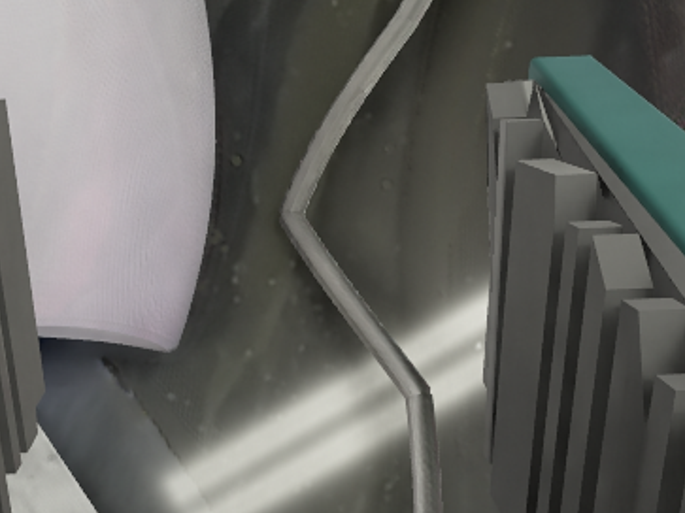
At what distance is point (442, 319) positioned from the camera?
6.89 inches

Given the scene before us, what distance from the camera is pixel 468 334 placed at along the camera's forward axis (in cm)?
17.5

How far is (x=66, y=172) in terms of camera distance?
0.12 metres

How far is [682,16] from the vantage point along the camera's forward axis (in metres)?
0.19

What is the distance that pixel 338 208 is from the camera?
0.579 ft

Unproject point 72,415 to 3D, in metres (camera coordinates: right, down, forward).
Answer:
(-0.040, 0.024, 0.163)

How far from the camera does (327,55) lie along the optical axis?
182 mm

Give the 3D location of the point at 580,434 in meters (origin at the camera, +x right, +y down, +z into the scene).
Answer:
(0.011, 0.008, 0.053)

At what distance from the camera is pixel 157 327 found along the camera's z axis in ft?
0.49

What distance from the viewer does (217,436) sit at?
0.544 feet

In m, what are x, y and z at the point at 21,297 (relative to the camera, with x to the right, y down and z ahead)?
(-0.022, 0.003, 0.075)

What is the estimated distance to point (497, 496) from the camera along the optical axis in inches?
2.79

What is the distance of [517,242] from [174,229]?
0.298 feet
